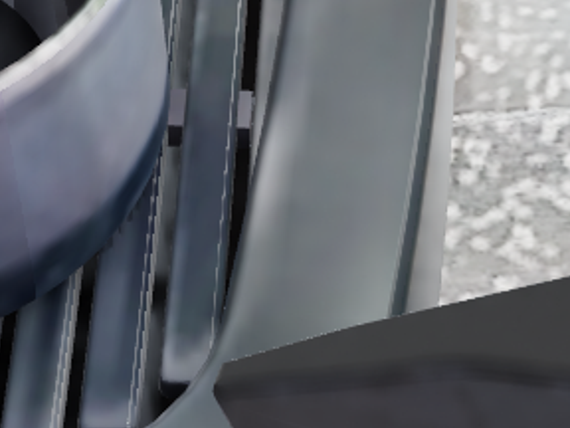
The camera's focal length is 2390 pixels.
What is the depth value of the drip tray grid located at 216,58? Answer in cm. Just the number.
Answer: 30.0
Between pixel 545,52 and the drip tray grid located at 216,58, what's the distance? Answer in cm. Just the number.
Answer: 132.4
In this image, is pixel 511,177 over 300cm away from the camera? (yes/no)
Answer: No.
In this image, which is closer: pixel 131,36 or pixel 446,401?
Answer: pixel 446,401
From the camera, how far is pixel 177,357? Answer in cm. Just the number.
Answer: 27.2
